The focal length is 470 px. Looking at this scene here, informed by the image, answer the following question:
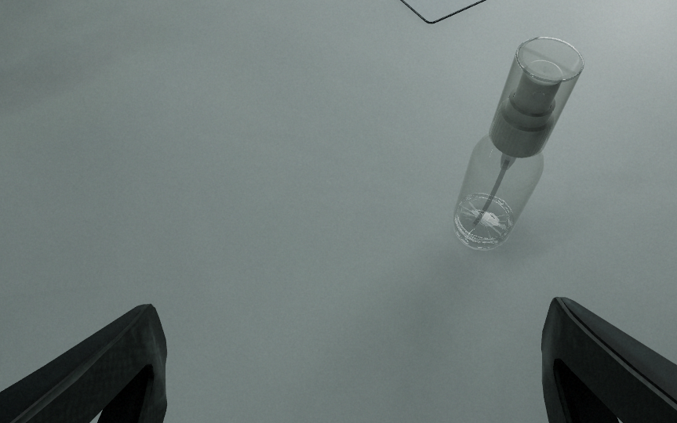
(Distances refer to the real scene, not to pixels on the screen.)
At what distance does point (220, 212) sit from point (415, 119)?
137 mm

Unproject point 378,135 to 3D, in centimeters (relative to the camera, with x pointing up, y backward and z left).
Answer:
(4.9, -30.0, -2.6)

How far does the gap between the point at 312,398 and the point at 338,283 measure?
0.058 m

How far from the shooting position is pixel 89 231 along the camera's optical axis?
0.893 ft

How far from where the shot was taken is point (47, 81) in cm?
33.9

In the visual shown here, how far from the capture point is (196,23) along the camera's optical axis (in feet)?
1.205

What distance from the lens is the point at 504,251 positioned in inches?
9.95

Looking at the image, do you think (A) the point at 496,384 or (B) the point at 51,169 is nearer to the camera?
(A) the point at 496,384

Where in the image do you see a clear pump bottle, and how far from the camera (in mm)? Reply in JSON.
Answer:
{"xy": [491, 210], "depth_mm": 216}

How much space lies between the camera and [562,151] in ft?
0.939

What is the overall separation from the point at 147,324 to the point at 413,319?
6.39 inches

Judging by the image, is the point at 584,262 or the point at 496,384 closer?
the point at 496,384

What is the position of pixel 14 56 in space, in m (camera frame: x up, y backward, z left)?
(0.114, -0.355, 0.238)

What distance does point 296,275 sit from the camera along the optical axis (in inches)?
9.90

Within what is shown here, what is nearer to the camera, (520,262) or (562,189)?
(520,262)

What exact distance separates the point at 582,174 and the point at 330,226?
154 millimetres

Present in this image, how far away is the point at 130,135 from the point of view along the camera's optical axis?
0.309 meters

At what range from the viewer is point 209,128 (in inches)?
12.19

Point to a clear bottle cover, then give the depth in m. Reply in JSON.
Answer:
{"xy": [514, 126], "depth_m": 0.176}
